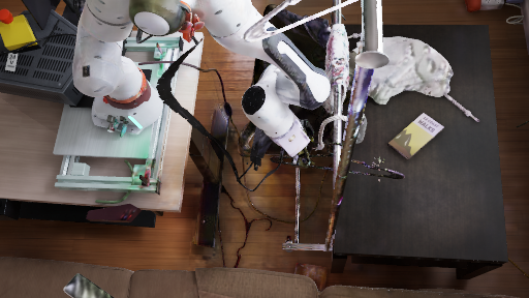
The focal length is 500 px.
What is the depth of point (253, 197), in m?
2.236
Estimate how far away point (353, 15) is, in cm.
252.5
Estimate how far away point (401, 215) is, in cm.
169.7
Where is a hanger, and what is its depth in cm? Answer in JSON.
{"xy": [246, 221], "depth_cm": 219.4}
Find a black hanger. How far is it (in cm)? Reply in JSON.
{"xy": [397, 176], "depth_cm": 151.7}
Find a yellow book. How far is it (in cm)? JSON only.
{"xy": [413, 144], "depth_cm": 176.1}
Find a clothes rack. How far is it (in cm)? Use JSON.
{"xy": [365, 71], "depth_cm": 66.2}
